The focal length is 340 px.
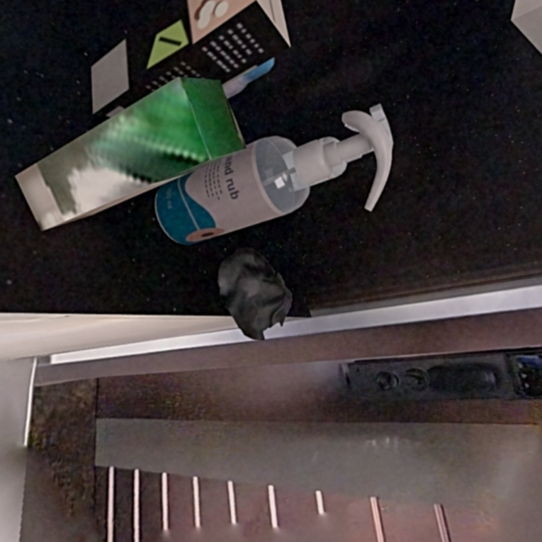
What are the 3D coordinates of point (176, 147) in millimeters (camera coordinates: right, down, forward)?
(-46, -60, 148)

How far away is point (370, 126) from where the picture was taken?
0.726ft

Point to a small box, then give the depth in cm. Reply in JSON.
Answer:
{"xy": [237, 33], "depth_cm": 19.9}

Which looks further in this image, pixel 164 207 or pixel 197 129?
pixel 164 207

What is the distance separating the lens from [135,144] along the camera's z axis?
155 mm

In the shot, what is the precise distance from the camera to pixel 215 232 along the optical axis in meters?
0.29

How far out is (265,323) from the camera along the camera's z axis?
41.9cm

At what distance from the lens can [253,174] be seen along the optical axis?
0.800 ft

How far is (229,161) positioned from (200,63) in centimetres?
7.2

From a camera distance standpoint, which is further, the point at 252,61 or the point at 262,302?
the point at 262,302

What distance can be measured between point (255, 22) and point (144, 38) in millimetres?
92

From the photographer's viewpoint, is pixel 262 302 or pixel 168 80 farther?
pixel 262 302

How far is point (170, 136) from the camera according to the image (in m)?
0.15

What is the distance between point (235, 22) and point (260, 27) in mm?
17

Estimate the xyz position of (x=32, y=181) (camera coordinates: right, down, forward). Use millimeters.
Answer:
(-147, -57, 190)

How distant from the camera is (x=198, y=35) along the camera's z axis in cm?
19.8

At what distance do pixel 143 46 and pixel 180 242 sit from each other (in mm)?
163

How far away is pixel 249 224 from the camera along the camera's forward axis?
284 mm
